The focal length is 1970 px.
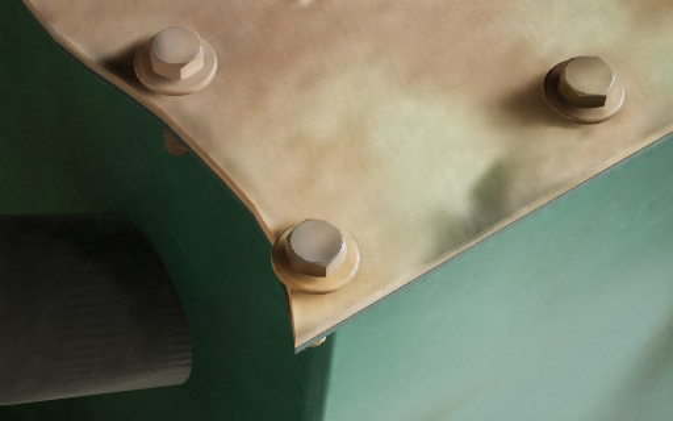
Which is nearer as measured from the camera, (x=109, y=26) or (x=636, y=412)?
(x=109, y=26)

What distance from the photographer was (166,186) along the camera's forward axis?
0.687 m

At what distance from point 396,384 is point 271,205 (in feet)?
0.530

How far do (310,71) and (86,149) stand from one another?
19.2cm

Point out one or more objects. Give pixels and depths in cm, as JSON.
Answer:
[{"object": "lid bolt", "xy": [321, 246], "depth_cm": 52.4}]

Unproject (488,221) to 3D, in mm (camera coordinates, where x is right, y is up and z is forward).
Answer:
(42, -3, 542)

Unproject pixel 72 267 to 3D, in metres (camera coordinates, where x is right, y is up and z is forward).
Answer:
(-0.092, -0.020, 0.688)

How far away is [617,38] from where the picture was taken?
585 millimetres

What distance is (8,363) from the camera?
0.668m

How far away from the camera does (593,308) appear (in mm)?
747

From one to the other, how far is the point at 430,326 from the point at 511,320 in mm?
49

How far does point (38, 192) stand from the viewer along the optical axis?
0.814 meters

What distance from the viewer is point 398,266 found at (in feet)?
1.746

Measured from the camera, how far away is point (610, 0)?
23.37 inches

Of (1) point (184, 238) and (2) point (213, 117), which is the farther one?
(1) point (184, 238)

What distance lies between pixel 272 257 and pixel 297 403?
0.150 m

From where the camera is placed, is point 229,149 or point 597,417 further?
point 597,417

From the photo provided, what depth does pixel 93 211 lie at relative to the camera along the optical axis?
765 millimetres
